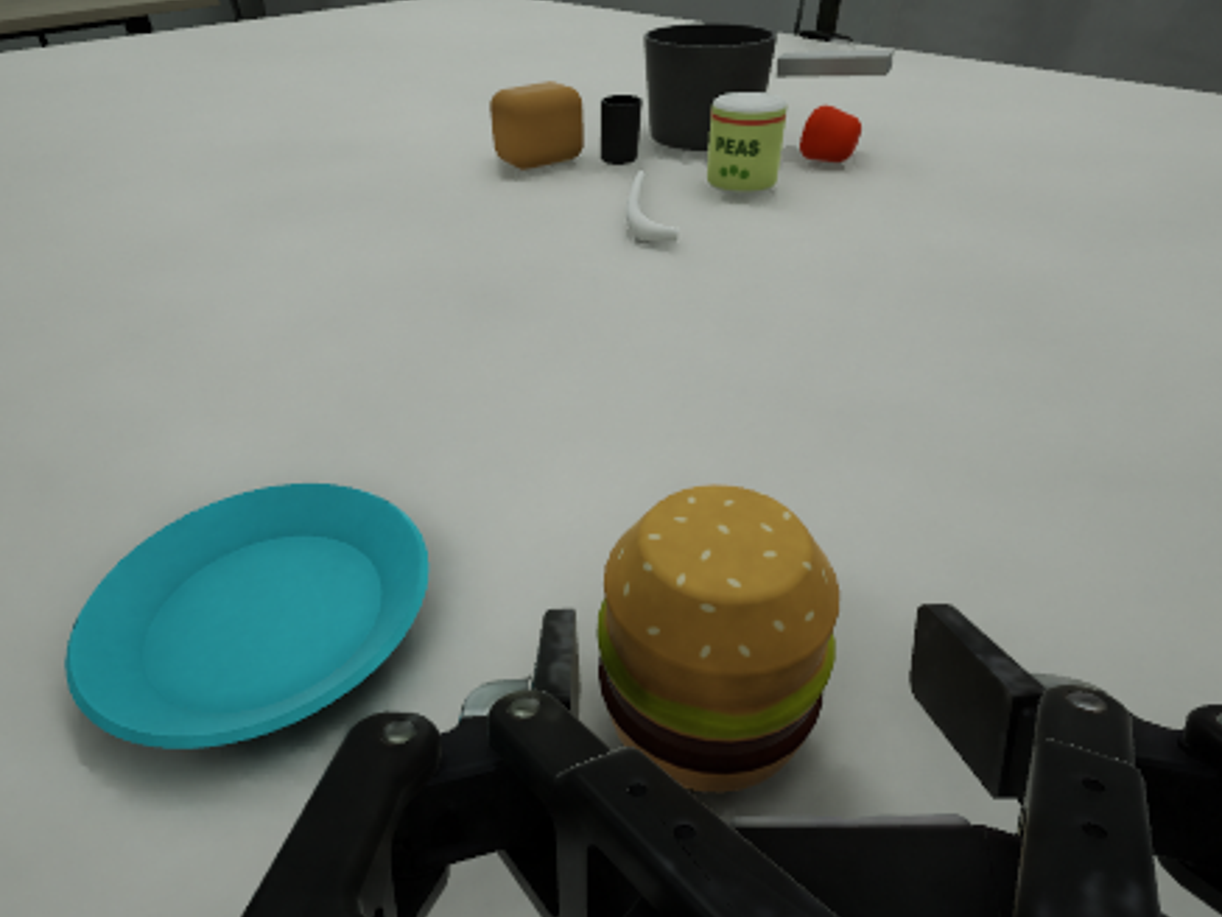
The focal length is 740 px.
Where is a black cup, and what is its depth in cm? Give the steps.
Location: (619, 118)
Opposite edges: (622, 95), (622, 164)
Size in the image = 164 − 95 = 69 px
Real size ≈ 4.8 cm
Distance = focal length × real size / size in the image = 740 × 4.8 / 69 = 51.5 cm
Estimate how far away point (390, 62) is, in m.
0.849
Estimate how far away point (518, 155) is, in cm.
51.5
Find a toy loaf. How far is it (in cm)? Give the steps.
Location: (557, 127)
Opposite edges: (492, 133), (583, 117)
Size in the image = √((583 − 492)² + (133 − 117)²) = 92 px
Real size ≈ 6.5 cm
Distance = focal length × real size / size in the image = 740 × 6.5 / 92 = 52.3 cm
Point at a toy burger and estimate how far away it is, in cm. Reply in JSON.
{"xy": [697, 658], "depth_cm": 14.1}
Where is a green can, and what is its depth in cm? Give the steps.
Location: (748, 160)
Opposite edges: (710, 139), (782, 145)
Size in the image = √((782 − 710)² + (145 − 139)²) = 72 px
Real size ≈ 4.4 cm
Distance = focal length × real size / size in the image = 740 × 4.4 / 72 = 45.2 cm
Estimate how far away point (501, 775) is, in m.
0.111
